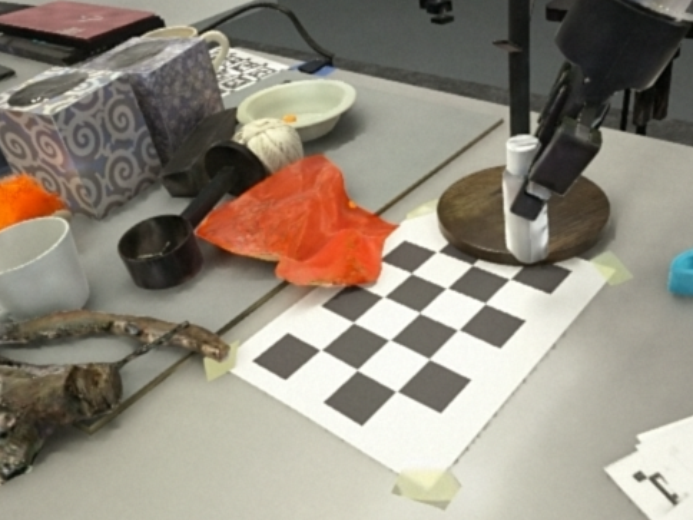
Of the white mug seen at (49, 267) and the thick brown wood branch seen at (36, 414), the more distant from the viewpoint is the white mug.
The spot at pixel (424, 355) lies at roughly 573 millimetres from the camera.
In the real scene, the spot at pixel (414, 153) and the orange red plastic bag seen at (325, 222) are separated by 185 millimetres, point to point.
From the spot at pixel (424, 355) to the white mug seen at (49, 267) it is 330 millimetres.
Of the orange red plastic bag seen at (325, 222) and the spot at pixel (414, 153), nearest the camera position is the orange red plastic bag seen at (325, 222).
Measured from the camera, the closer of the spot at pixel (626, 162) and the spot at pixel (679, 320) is the spot at pixel (679, 320).
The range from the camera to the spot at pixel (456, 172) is 810 millimetres.
